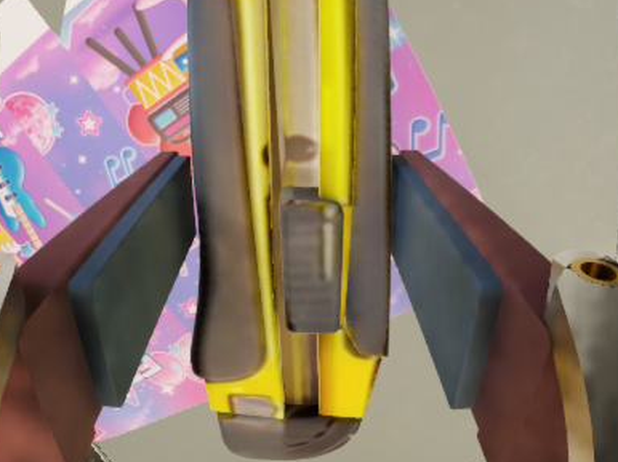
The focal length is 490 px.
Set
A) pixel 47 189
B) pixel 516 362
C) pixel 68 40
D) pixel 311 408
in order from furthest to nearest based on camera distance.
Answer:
pixel 47 189 → pixel 68 40 → pixel 311 408 → pixel 516 362

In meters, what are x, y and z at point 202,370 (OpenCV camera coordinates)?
(-0.026, 0.034, 0.113)

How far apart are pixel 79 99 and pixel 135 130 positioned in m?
0.024

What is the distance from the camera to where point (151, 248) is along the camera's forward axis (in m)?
0.075

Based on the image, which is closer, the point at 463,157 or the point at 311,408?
the point at 311,408

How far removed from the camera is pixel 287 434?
0.126m

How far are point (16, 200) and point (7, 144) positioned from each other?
25mm

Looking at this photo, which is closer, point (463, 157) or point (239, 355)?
point (239, 355)

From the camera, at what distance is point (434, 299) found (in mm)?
70

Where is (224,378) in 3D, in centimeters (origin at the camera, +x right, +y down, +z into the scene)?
(-2.1, 3.6, 11.5)

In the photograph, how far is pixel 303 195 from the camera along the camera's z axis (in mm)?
93

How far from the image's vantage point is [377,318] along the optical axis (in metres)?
0.108

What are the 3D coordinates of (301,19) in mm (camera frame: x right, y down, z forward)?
(-1, -38, 81)

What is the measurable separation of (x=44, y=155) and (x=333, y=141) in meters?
0.134

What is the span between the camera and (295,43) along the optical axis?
8.4 cm

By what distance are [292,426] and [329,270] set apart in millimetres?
54

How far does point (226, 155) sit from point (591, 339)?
7.0 cm

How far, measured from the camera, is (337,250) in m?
0.095

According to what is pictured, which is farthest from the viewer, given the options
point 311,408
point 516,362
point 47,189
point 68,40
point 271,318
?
point 47,189

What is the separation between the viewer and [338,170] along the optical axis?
9.0 cm

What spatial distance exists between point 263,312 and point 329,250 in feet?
0.076

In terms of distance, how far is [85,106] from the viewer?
0.159m

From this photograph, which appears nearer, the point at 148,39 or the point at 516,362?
the point at 516,362
